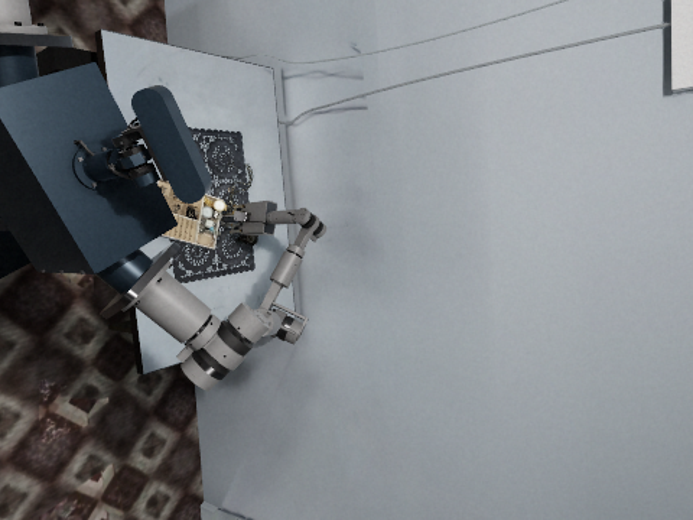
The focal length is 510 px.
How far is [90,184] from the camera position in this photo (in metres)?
0.747

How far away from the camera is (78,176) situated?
2.411ft

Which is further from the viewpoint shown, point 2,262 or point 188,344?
point 2,262

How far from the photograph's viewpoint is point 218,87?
5.218 feet

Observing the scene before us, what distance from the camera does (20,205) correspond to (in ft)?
2.563

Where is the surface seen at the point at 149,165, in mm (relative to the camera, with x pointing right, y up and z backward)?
(-266, 127, -687)

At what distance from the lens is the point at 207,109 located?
5.111 ft

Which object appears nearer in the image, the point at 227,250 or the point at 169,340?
the point at 169,340

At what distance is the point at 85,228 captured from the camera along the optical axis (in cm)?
75.0

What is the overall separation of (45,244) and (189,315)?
9.88 inches

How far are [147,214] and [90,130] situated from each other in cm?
14.8

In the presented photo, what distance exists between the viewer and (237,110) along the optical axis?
5.405 ft

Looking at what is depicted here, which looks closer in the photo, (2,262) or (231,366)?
(231,366)

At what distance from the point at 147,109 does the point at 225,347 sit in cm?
45.5

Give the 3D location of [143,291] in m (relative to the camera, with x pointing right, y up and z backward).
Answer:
(-0.342, -0.052, -0.859)

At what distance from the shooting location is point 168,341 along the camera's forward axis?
1.458m

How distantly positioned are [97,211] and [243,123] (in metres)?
0.978
